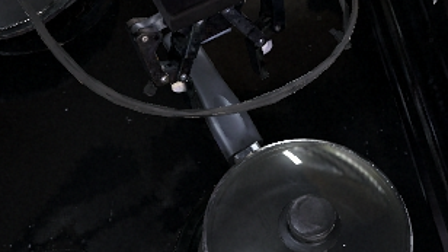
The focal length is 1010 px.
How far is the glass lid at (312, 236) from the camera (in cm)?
92.3
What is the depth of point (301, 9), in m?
1.138
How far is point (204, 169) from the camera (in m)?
1.053
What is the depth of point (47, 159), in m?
1.046
